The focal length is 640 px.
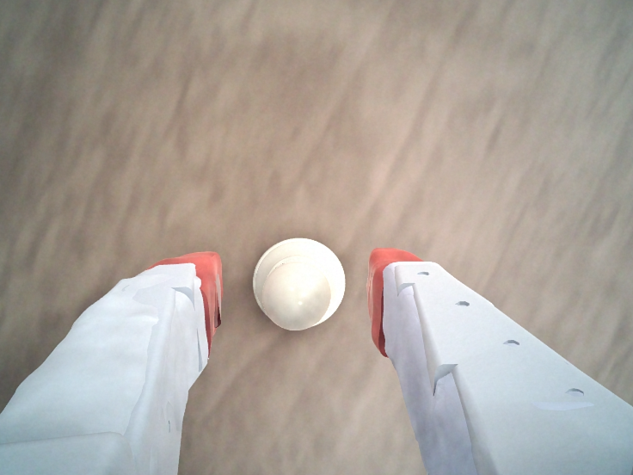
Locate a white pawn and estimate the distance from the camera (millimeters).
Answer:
(316, 291), 110 millimeters

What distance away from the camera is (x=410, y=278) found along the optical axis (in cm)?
8.6

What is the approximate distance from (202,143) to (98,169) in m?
0.02

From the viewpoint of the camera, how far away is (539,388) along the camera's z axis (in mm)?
62

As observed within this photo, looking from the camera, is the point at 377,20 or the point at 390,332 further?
the point at 377,20

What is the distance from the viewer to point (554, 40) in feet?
0.46

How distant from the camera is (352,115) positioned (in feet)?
0.46

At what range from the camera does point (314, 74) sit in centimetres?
14.0

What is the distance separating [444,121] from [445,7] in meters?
0.03

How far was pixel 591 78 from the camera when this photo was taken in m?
0.14

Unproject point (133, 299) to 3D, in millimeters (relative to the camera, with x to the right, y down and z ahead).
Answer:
(-23, 8, 83)

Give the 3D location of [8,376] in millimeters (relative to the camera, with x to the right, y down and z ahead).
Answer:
(-68, 30, 141)

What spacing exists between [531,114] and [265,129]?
58 mm

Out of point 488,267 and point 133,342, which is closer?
point 133,342

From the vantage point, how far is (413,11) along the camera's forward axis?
0.457 ft

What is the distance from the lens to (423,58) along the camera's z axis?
140 millimetres

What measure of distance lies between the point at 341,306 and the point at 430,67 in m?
0.06

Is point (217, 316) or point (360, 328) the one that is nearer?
point (217, 316)
